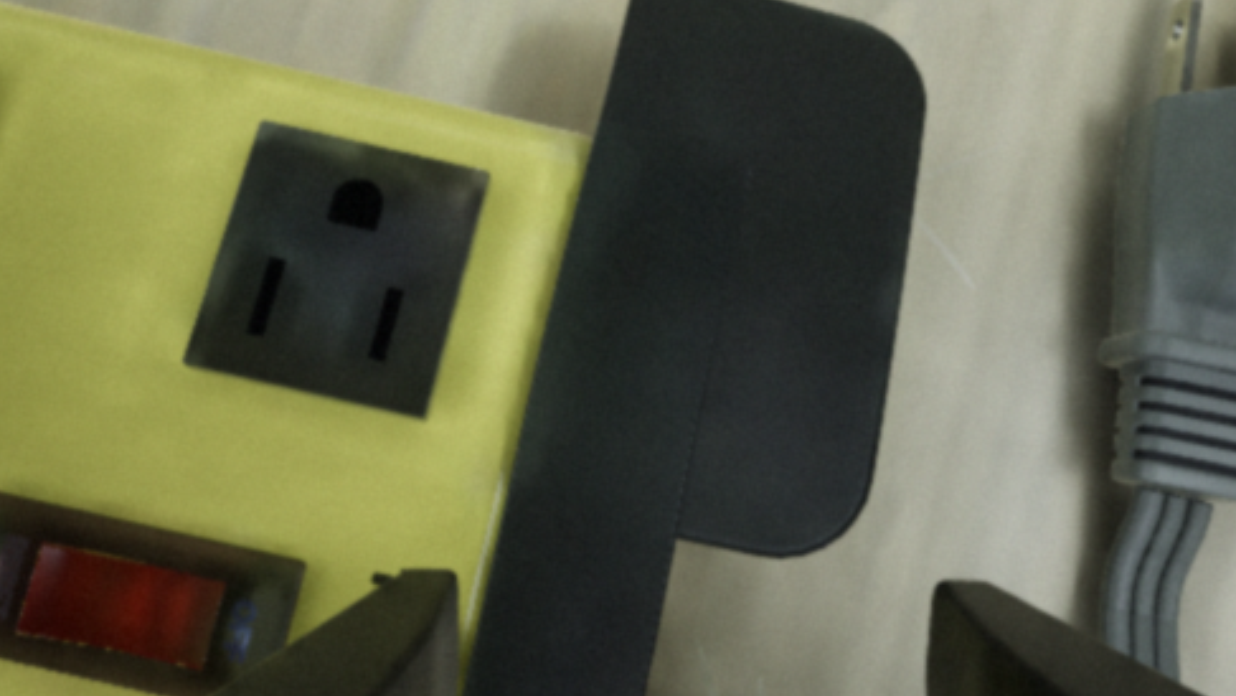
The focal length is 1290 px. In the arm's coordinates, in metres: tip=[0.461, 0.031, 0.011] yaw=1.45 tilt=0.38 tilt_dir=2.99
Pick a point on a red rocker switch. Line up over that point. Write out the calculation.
Red rocker switch: at (105, 600)
Where the gripper would land: (651, 563)
Gap right in the picture ≈ -0.055 m
Gap up in the picture ≈ 0.000 m
Picture right, in the arm's axes = (cos(yaw), sin(yaw)) = (cos(1.45), sin(1.45)) = (0.121, 0.993)
Picture up, in the arm's axes = (-sin(yaw), cos(yaw)) = (-0.993, 0.121)
Move = gap right × picture right + gap up × picture up = -0.055 × (0.121, 0.993) + 0.000 × (-0.993, 0.121) = (-0.007, -0.055) m
Goal = tip + move = (0.461, 0.031) + (-0.007, -0.055) = (0.454, -0.024) m
Length of the move = √((-0.007)² + (-0.055)²) = 0.055 m
Lined up before moving (within 0.02 m)? 0.055 ≥ 0.02, so no
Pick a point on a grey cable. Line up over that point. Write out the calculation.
Grey cable: at (1145, 636)
Where the gripper would land: (651, 563)
Gap right in the picture ≈ 0.063 m
Gap up in the picture ≈ -0.007 m
Picture right, in the arm's axes = (cos(yaw), sin(yaw)) = (cos(1.45), sin(1.45)) = (0.121, 0.993)
Picture up, in the arm's axes = (-sin(yaw), cos(yaw)) = (-0.993, 0.121)
Move = gap right × picture right + gap up × picture up = 0.063 × (0.121, 0.993) + (-0.007) × (-0.993, 0.121) = (0.015, 0.062) m
Goal = tip + move = (0.461, 0.031) + (0.015, 0.062) = (0.476, 0.093) m
Length of the move = √(0.015² + 0.062²) = 0.064 m
Lined up before moving (within 0.02 m)? 0.064 ≥ 0.02, so no
